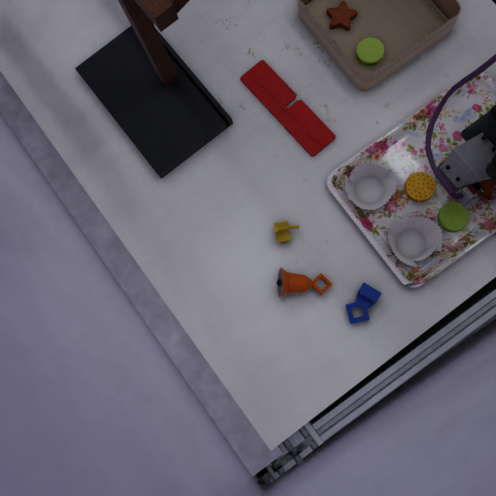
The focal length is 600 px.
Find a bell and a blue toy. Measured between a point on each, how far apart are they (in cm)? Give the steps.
Bell: pixel (284, 280), depth ≈ 86.8 cm
Blue toy: pixel (363, 299), depth ≈ 88.0 cm
Difference across the image ≈ 12.0 cm
Depth difference = 88.0 - 86.8 = 1.2 cm
Straight-line distance = √(difference across the image² + depth difference²) = √(12.0² + 1.2²) = 12.1 cm
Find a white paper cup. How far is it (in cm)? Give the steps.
Pixel: (418, 245)
Opposite edges: (393, 252), (436, 223)
Size in pixels = √((436 - 393)² + (252 - 223)²) = 52 px
True size ≈ 7.4 cm
Distance from the camera = focal length · true size / size in pixels = 600 · 7.4 / 52 = 85.4 cm
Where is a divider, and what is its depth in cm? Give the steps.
Pixel: (317, 137)
Opposite edges: (251, 68), (324, 147)
Size in pixels = √((324 - 251)² + (147 - 68)²) = 108 px
True size ≈ 18.1 cm
Distance from the camera = focal length · true size / size in pixels = 600 · 18.1 / 108 = 100.6 cm
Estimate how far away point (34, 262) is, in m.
0.485
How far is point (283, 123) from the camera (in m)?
0.958
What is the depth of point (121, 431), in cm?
45.6
